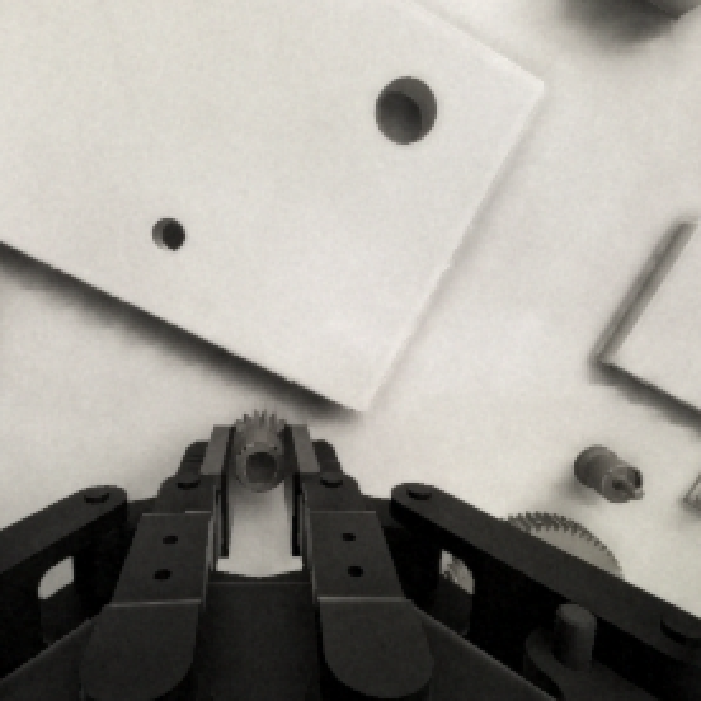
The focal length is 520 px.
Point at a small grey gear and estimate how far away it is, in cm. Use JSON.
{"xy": [250, 468], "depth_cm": 16.0}
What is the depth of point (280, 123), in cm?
13.9
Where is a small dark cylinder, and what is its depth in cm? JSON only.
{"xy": [595, 471], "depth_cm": 16.8}
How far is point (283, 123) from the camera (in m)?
0.139
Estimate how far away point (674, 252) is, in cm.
15.9
